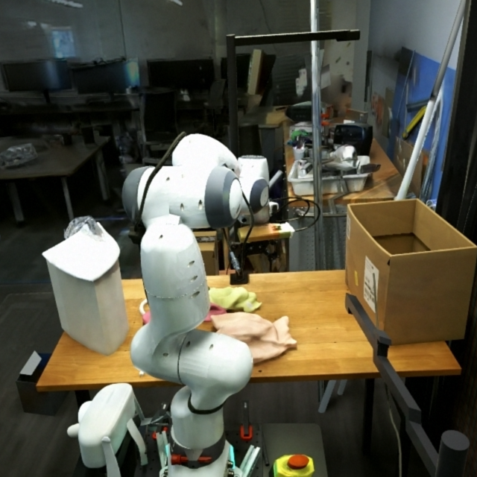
Give me the longest visible dimension of the white container. [cm]
46cm
